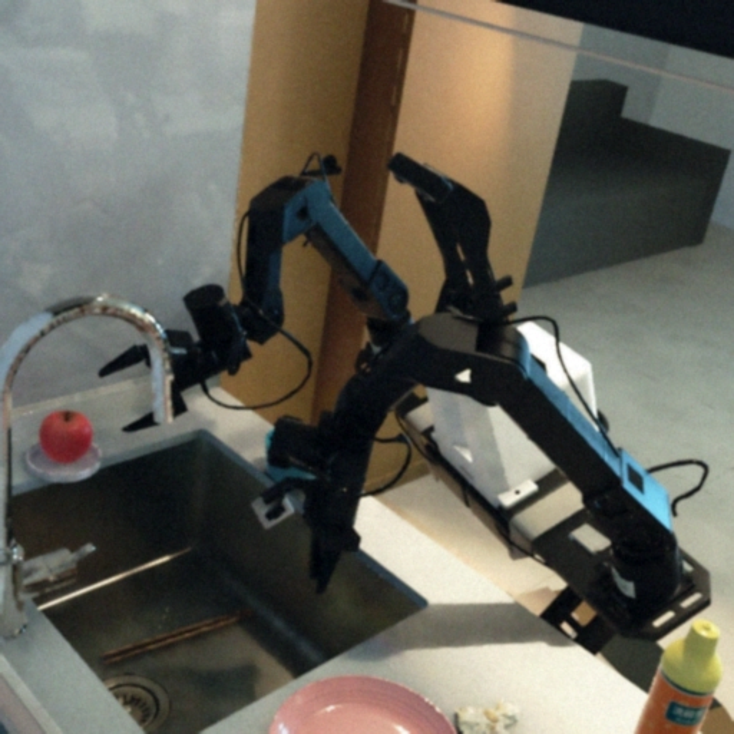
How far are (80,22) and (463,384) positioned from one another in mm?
677

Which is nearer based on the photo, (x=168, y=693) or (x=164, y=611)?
(x=168, y=693)

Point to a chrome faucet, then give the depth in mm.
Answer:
(65,559), 1090 mm

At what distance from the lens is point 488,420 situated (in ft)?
4.564

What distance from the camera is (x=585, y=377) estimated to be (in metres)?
1.440

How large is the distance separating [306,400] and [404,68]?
3.163 feet

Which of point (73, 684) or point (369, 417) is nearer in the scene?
point (73, 684)

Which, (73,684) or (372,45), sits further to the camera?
(372,45)

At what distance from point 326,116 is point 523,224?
0.797 m

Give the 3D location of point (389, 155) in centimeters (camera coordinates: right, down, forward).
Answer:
(5.4, -51.5, 237.9)

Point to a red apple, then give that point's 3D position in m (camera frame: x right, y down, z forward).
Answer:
(56,439), at (-0.428, 0.100, 1.348)

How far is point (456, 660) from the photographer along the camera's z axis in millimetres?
1150

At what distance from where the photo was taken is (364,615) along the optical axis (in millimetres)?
1332

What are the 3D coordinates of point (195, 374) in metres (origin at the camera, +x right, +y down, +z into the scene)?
(-0.242, 0.011, 1.383)

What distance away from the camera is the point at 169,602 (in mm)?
1481

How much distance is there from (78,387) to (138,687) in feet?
1.477

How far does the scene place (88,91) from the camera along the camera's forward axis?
1.291 m

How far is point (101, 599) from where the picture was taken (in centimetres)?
146.3

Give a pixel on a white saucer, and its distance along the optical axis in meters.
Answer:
(89, 468), 1.386 meters

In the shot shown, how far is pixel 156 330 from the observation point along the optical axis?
1033 mm
